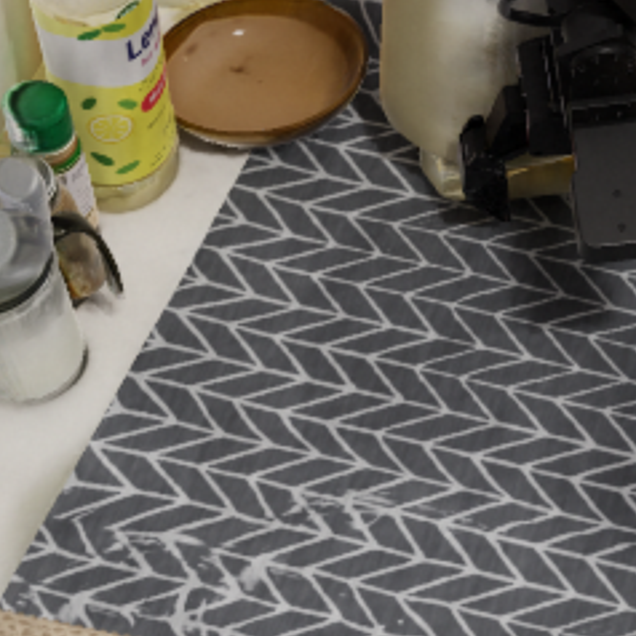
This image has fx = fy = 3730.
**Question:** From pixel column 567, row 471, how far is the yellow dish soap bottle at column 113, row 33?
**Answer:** 0.38 m.

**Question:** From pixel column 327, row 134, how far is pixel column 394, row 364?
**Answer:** 0.21 m.

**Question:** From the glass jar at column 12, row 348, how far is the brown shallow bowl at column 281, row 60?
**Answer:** 0.33 m.

